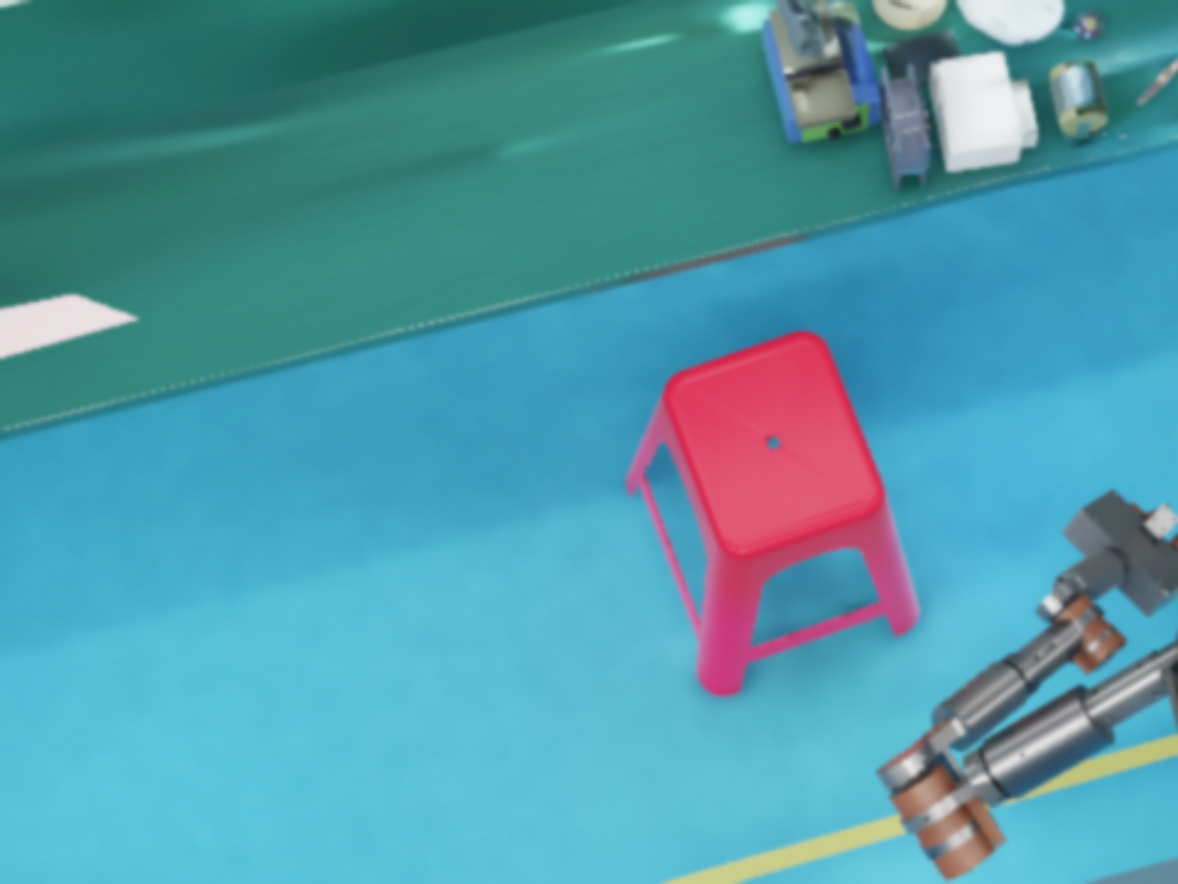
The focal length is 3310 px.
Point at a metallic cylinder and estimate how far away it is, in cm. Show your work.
Location: (1073, 77)
Edges: (1070, 61), (1087, 137)
Span in the image = sqrt((1087 - 1070)^2 + (137 - 61)^2) = 78 px
True span ≈ 10.1 cm
Distance = focal length * true span / span in the image = 3310 * 10.1 / 78 = 428.6 cm
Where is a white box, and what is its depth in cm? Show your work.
Location: (968, 131)
Edges: (972, 56), (994, 163)
Span in the image = sqrt((994 - 972)^2 + (163 - 56)^2) = 109 px
True span ≈ 13.9 cm
Distance = focal length * true span / span in the image = 3310 * 13.9 / 109 = 422.1 cm
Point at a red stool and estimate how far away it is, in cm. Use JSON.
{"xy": [703, 406], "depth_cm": 433.5}
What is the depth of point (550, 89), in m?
4.26
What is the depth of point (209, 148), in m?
4.23
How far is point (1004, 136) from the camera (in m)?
4.18
